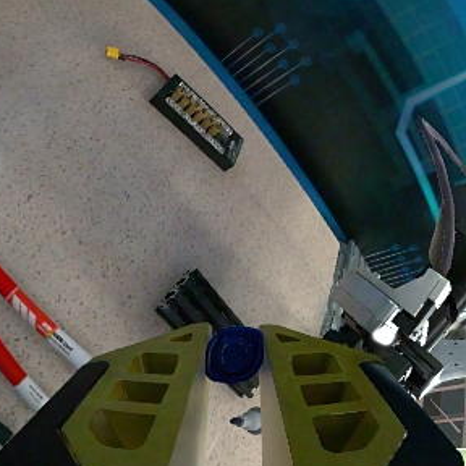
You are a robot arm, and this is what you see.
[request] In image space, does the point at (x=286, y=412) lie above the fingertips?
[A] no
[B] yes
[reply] [A]
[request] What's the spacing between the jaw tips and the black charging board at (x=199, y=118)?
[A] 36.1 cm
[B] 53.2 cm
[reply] [A]
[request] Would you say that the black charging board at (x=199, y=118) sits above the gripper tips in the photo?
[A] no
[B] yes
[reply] [B]
